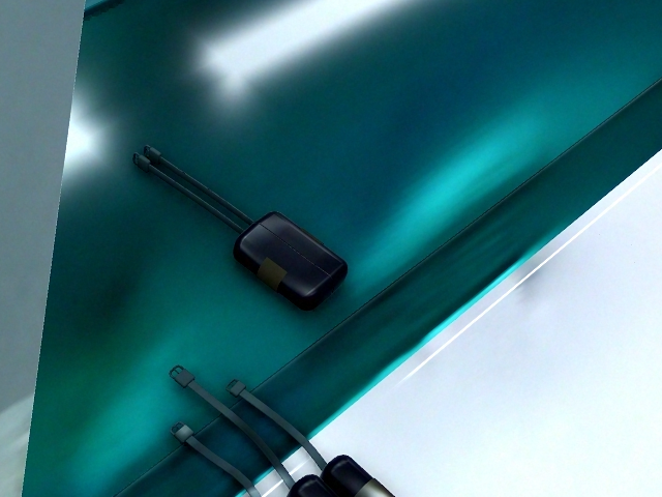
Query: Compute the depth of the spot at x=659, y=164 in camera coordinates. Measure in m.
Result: 1.37 m.
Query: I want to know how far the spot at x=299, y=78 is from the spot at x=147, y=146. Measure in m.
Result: 0.19 m.
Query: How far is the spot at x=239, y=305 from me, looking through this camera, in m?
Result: 1.15 m.
